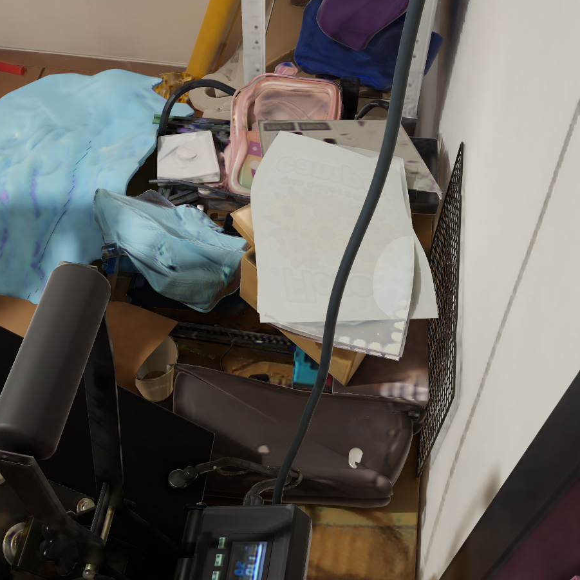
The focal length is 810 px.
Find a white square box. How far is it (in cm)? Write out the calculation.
Position in the image: (192, 161)
Edges: (157, 160), (216, 155)
Apparent size = √((216 − 157)² + (160 − 155)²) = 59 px
Real size ≈ 9.5 cm
Depth = focal length × real size ÷ apparent size = 810 × 9.5 ÷ 59 = 130.4 cm
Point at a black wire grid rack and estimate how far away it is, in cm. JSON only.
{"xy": [454, 354], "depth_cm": 89.8}
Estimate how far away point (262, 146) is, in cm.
110.7
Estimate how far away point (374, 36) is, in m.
1.279
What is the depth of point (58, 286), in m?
0.445
